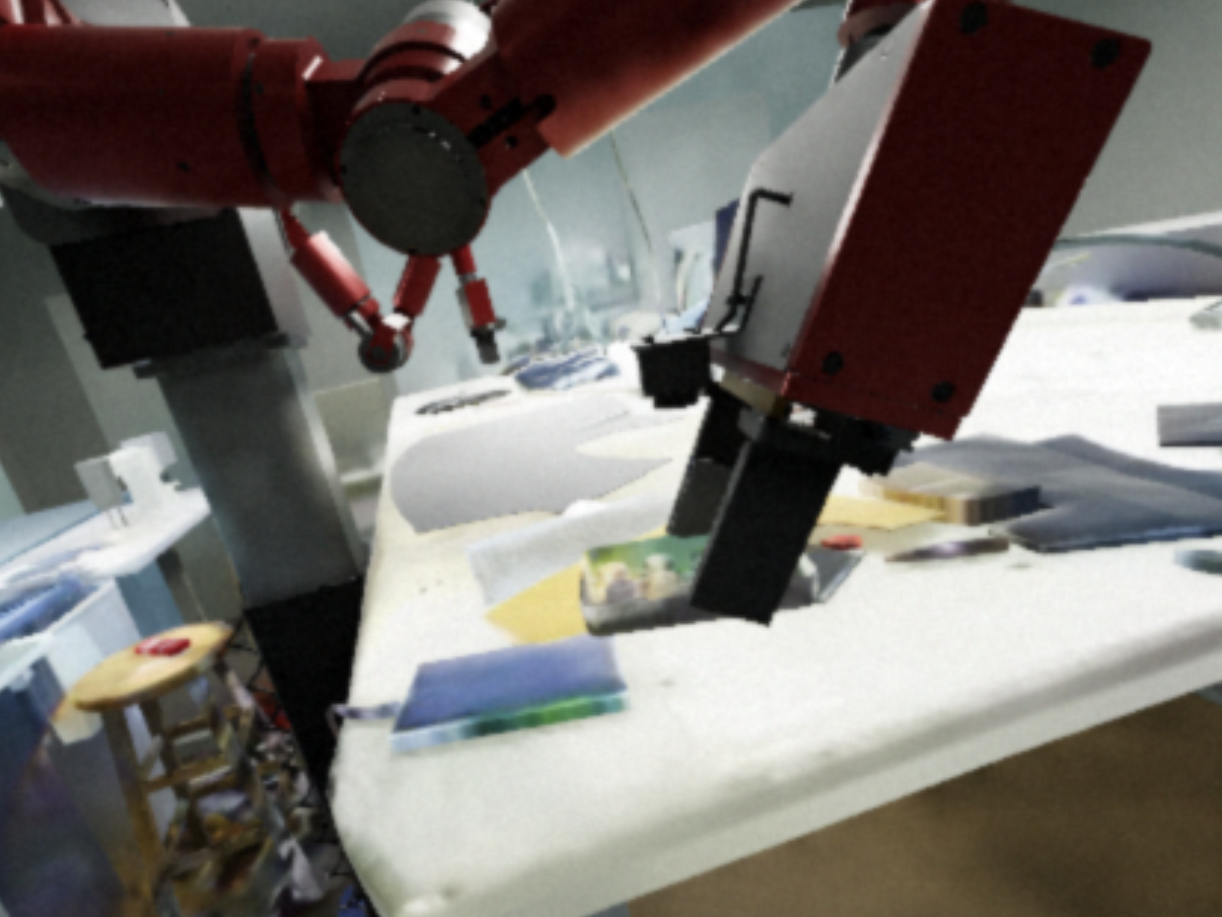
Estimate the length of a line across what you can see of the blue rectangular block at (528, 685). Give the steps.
Real size ≈ 12.5 cm
Edge pixels: (402, 709), (620, 669)
Size in pixels = √((620 − 402)² + (709 − 669)²) = 222 px
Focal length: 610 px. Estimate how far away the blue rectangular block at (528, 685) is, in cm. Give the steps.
Depth = focal length × real size / size in pixels = 610 × 12.5 / 222 = 34.3 cm
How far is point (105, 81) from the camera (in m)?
0.304
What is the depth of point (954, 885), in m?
0.845
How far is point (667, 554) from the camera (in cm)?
26.4
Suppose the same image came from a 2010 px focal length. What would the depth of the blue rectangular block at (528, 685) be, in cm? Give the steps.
Depth = focal length × real size / size in pixels = 2010 × 12.5 / 222 = 113.2 cm
